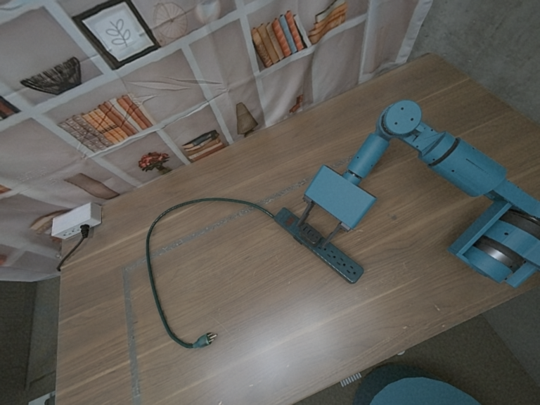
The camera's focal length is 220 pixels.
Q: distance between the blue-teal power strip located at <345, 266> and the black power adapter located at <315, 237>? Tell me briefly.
approx 10.2 cm
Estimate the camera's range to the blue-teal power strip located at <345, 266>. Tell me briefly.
Somewhere near 53.7 cm.
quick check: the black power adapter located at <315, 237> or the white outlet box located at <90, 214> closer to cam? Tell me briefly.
The black power adapter is nearer the lens.
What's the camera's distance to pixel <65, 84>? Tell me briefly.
Depth: 47.6 cm.
